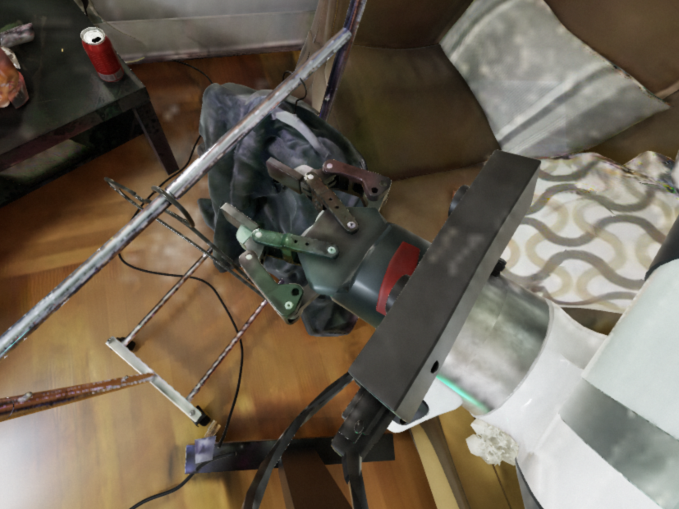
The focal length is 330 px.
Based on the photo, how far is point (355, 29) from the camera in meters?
0.499

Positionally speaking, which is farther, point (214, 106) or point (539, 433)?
point (214, 106)

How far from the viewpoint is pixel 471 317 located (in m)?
0.199

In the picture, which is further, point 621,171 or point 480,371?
point 621,171

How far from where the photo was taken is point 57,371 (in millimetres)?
960

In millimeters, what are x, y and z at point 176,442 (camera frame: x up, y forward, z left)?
(-570, 1014, 530)

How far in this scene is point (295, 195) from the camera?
2.289 feet

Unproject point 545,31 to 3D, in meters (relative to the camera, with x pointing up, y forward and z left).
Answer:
(0.652, 0.959, -0.566)

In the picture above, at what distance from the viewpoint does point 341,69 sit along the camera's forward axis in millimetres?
570

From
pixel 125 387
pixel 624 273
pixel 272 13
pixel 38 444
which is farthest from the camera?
pixel 272 13

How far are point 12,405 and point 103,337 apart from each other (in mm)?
773

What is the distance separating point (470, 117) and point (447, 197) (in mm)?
325

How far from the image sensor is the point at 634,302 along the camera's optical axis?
15.5 cm

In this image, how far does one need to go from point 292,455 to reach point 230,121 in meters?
0.878

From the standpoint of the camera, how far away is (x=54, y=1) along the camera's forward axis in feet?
2.662

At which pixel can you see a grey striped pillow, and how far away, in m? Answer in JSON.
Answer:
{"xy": [552, 91], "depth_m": 0.943}

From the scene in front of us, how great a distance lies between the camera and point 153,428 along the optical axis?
100.5 cm

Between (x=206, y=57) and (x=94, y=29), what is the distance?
2.591 feet
